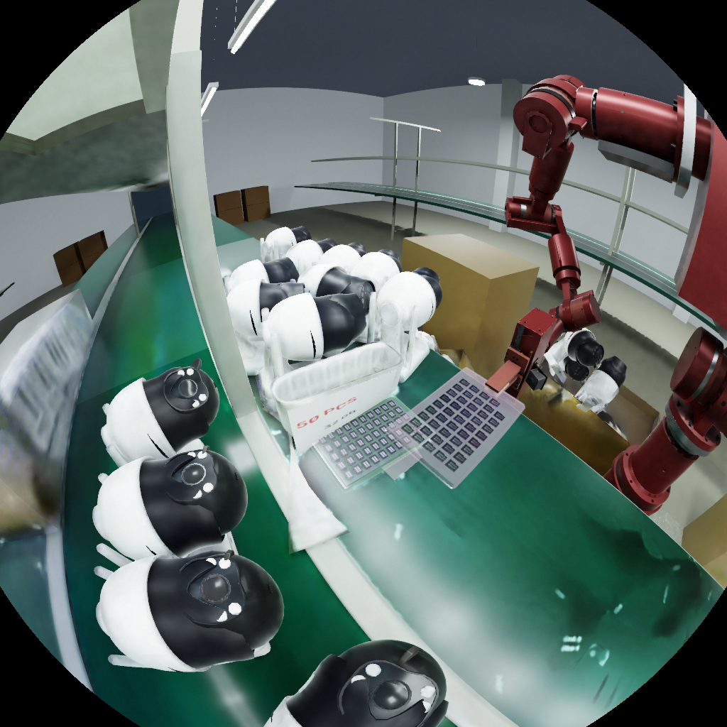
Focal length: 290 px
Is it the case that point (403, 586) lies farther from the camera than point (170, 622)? yes
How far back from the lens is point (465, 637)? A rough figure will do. around 0.20 metres
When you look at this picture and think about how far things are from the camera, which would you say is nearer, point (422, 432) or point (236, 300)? point (422, 432)
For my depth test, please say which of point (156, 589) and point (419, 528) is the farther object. point (419, 528)
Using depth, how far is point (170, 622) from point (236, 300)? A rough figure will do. around 0.44 metres
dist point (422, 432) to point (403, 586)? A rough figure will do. around 0.18 metres
